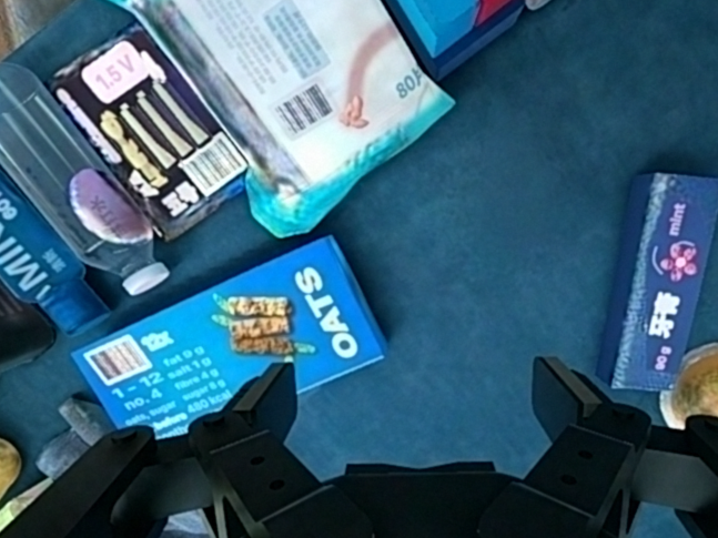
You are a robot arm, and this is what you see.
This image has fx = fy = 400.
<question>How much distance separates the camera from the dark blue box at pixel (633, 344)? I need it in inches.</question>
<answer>About 12.0 inches from the camera.</answer>
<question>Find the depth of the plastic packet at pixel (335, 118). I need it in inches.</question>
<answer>9.8 inches from the camera.</answer>
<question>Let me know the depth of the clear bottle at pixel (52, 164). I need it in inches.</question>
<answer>About 10.4 inches.</answer>
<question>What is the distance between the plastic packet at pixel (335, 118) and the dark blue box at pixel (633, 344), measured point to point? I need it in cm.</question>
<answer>Straight line: 26.7 centimeters.</answer>
